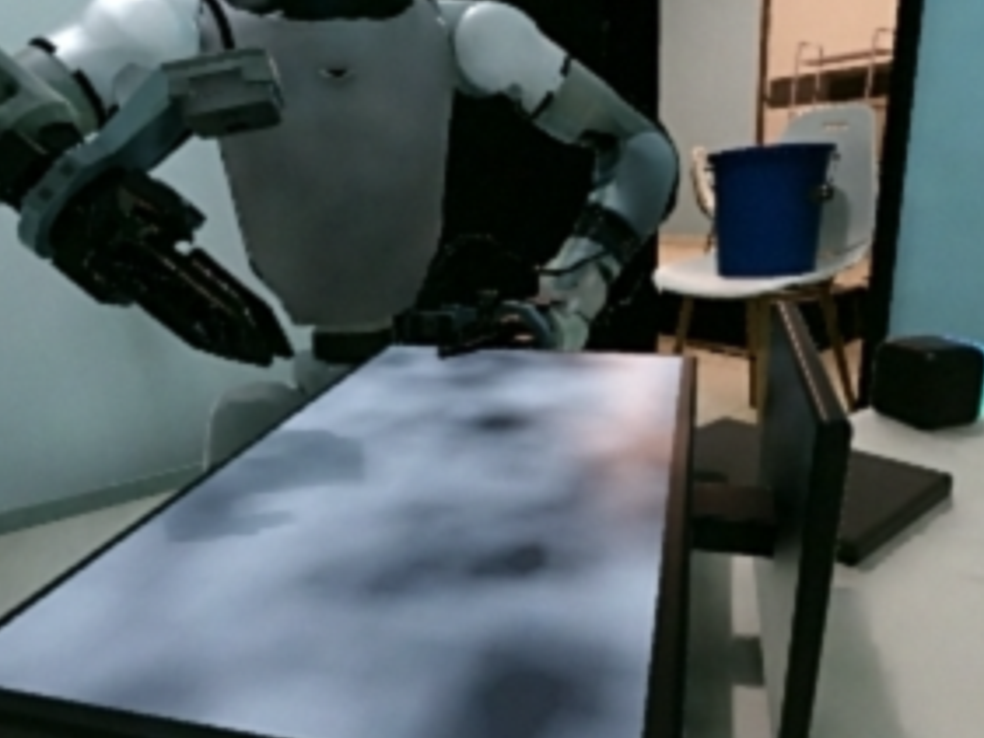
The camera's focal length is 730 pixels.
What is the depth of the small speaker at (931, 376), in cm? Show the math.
Actual size ≈ 8.6 cm
Edges: (931, 335), (931, 430)
Size in pixels = 430 - 335 = 95 px
Distance from the camera = focal length · actual size / size in pixels = 730 · 8.6 / 95 = 66.1 cm
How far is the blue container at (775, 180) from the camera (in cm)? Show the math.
Actual size ≈ 24.1 cm
Edges: (714, 211), (822, 211)
Size in pixels = 822 - 714 = 108 px
Distance from the camera = focal length · actual size / size in pixels = 730 · 24.1 / 108 = 162.9 cm
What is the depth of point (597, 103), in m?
0.670
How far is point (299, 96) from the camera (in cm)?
57.2
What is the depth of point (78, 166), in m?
0.308
